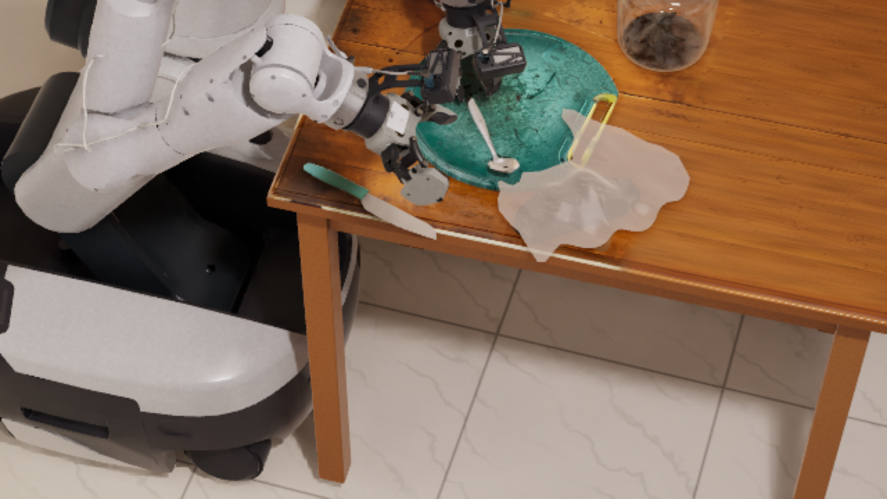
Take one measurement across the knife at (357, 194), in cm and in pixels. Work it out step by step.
Real size ≈ 22.0 cm
Opposite edges: (304, 164), (436, 239)
Size in the image = √((436 − 304)² + (239 − 164)²) = 152 px
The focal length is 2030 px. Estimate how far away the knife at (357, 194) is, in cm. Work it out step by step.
Depth = focal length × real size / size in the image = 2030 × 22.0 / 152 = 293.8 cm
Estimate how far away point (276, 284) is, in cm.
340.8
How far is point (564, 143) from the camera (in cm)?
284.3
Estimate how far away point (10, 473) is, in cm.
344.8
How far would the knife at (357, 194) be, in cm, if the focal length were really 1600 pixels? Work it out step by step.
Depth = focal length × real size / size in the image = 1600 × 22.0 / 152 = 231.6 cm
